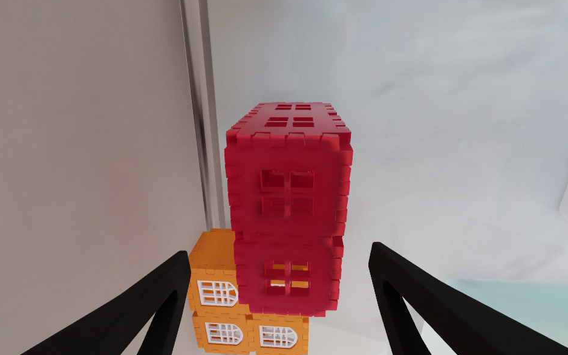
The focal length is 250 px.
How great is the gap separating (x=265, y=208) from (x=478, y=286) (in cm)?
22.2

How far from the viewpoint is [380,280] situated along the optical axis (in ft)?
0.332

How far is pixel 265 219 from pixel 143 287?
0.053m

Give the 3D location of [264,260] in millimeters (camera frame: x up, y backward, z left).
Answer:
(-42, -129, 10)

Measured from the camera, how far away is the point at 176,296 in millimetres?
97

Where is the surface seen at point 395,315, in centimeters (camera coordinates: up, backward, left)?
(-5.0, -9.2, -4.0)

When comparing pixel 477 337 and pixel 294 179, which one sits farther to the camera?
pixel 294 179

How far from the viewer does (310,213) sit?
0.118m

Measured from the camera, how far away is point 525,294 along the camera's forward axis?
22.4cm

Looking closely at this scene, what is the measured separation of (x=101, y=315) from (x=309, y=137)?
0.273 ft

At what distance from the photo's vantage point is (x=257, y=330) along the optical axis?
0.219 m

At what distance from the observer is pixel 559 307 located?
21.1cm

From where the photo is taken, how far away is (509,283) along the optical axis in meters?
0.235

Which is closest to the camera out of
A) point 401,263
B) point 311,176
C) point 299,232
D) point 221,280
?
point 401,263

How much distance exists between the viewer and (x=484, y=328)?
5.6 centimetres

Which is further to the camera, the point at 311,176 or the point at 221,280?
the point at 221,280

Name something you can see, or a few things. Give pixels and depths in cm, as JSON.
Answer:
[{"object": "red toy block", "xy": [314, 158], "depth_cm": 10.3}]

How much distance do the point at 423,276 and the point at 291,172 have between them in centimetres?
9.4
